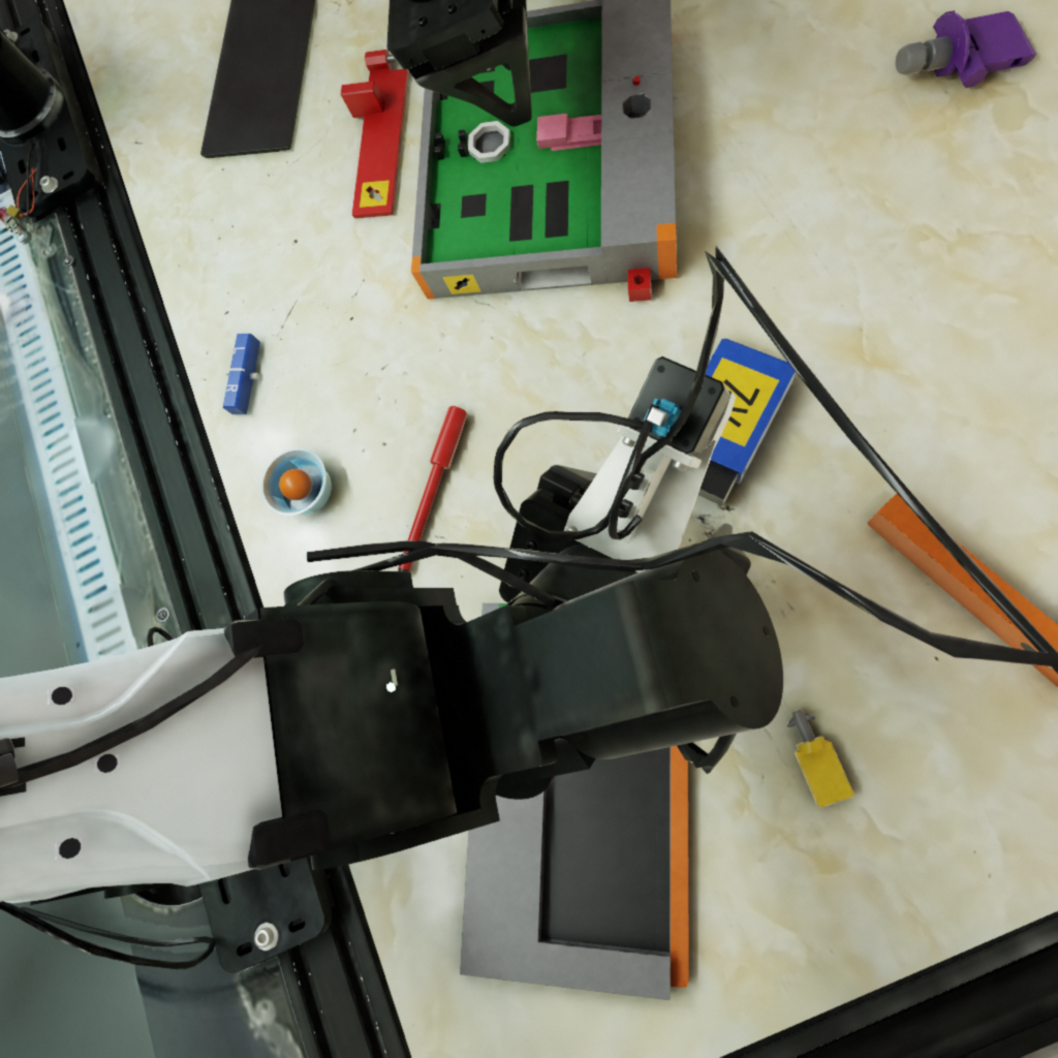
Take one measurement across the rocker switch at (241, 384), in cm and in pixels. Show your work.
Actual span ≈ 6.1 cm
Opposite edges: (236, 414), (252, 334)
Span in the image = √((252 - 236)² + (414 - 334)²) = 82 px
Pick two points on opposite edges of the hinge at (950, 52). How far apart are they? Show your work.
Actual span ≈ 8.8 cm
Opposite edges: (900, 73), (1019, 24)
Span in the image = √((1019 - 900)² + (73 - 24)²) = 129 px
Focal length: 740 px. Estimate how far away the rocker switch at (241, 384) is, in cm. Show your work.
Depth = focal length × actual span / span in the image = 740 × 6.1 / 82 = 55.0 cm
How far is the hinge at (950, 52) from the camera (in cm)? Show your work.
Depth = focal length × actual span / span in the image = 740 × 8.8 / 129 = 50.5 cm
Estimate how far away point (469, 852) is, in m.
0.432
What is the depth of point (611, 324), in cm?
51.3
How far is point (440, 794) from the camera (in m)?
0.221
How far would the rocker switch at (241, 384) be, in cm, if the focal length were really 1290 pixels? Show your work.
Depth = focal length × actual span / span in the image = 1290 × 6.1 / 82 = 96.0 cm
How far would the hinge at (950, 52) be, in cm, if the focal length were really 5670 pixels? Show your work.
Depth = focal length × actual span / span in the image = 5670 × 8.8 / 129 = 386.8 cm
